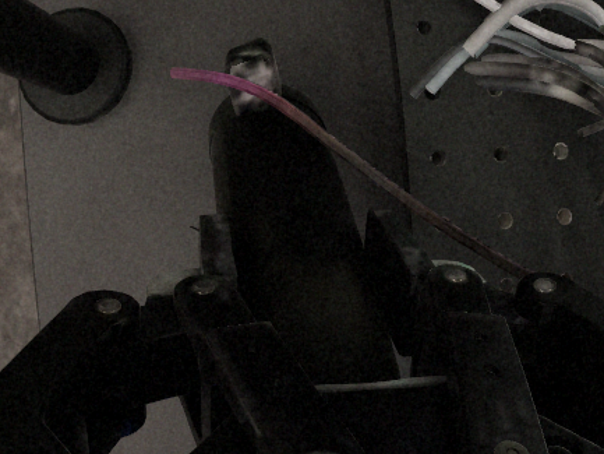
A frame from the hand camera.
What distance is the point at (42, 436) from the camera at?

85 mm

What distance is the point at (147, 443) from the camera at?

285 mm

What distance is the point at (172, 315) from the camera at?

128 mm

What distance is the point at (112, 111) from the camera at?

274 mm

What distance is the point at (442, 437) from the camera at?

95 mm

